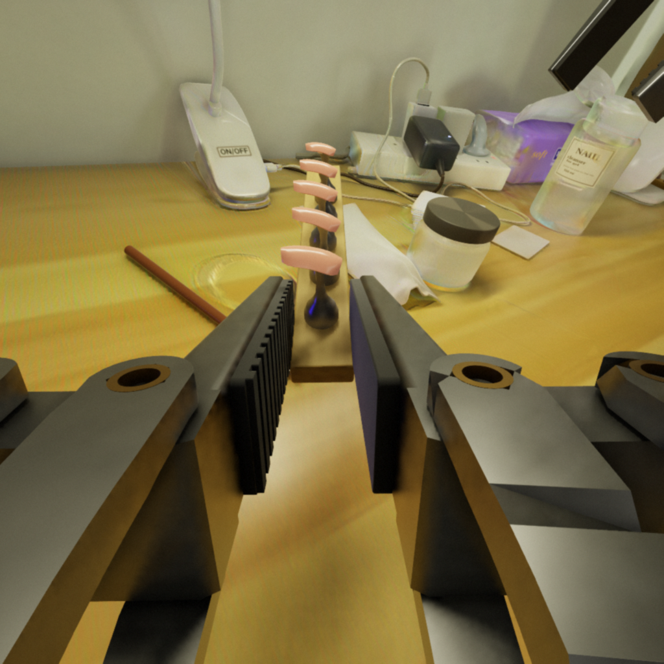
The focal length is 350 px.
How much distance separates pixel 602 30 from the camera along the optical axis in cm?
21.0

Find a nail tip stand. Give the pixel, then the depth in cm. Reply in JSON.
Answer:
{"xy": [324, 314], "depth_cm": 10.3}

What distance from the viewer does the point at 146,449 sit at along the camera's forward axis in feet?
0.09

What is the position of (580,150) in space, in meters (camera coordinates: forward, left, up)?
(0.328, -0.229, 0.167)

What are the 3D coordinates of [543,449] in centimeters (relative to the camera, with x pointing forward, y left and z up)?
(2.6, -1.6, -0.9)

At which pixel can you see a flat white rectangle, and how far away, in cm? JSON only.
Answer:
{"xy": [510, 239], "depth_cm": 33.4}

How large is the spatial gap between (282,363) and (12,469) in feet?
0.18

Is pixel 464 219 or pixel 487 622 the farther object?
pixel 464 219

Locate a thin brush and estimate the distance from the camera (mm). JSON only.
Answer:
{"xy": [171, 283], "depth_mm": 210}

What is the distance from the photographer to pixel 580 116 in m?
0.48

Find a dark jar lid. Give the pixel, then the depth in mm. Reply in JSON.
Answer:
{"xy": [485, 225], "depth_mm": 233}

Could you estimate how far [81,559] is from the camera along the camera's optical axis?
2.0cm

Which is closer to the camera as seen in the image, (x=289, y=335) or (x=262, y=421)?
(x=262, y=421)

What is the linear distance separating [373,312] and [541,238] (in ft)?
1.14

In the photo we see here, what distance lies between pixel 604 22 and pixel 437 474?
299 mm

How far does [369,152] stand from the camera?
383 mm

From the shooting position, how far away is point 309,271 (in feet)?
0.40

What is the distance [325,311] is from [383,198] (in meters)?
0.29

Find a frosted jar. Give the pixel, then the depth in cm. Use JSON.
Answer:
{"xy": [431, 262], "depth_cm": 25.0}

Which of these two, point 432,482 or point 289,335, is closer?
point 432,482

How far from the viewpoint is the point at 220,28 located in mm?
252

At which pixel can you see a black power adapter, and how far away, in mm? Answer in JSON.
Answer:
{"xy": [443, 148], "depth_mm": 349}

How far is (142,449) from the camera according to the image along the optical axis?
1.06 inches
